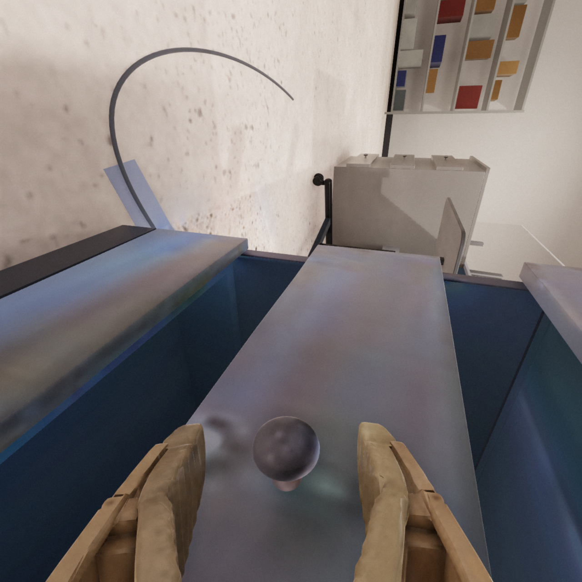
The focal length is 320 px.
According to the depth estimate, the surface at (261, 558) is 4.7 inches from the camera.
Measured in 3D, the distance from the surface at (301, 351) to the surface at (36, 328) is 8.4 inches.
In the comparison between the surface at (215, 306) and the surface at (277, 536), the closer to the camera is the surface at (277, 536).
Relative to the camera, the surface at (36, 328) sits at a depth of 10.0 inches.
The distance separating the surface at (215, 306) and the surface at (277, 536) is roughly 14.0 inches.
